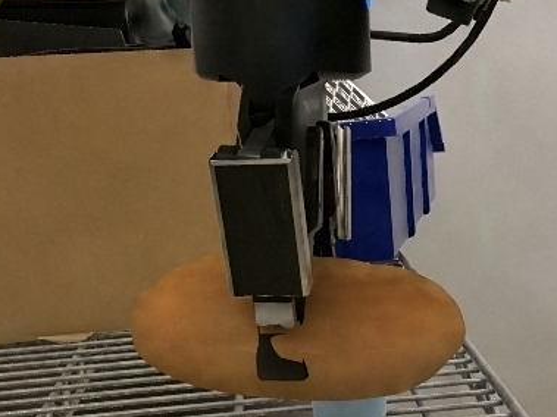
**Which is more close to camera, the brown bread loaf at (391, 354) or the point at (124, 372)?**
brown bread loaf at (391, 354)

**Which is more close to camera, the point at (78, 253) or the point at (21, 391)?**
point at (21, 391)

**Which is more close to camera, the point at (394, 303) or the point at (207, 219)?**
point at (394, 303)

